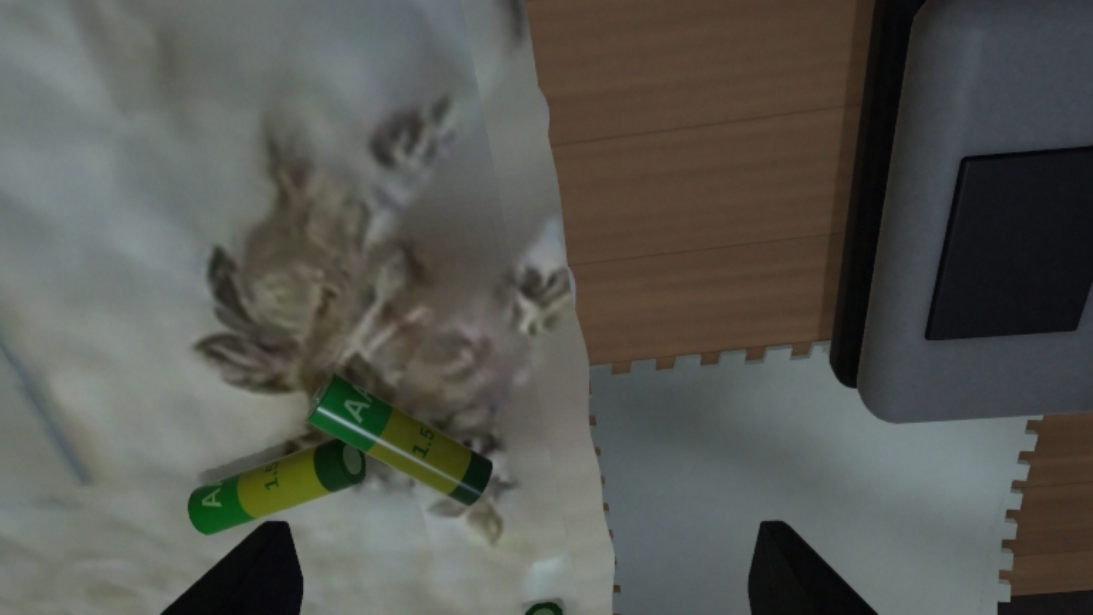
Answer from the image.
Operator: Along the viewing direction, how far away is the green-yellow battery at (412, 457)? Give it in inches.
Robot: 7.6 inches
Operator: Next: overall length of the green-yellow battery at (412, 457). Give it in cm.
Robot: 5.1 centimeters
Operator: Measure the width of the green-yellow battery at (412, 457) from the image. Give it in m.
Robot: 0.014 meters
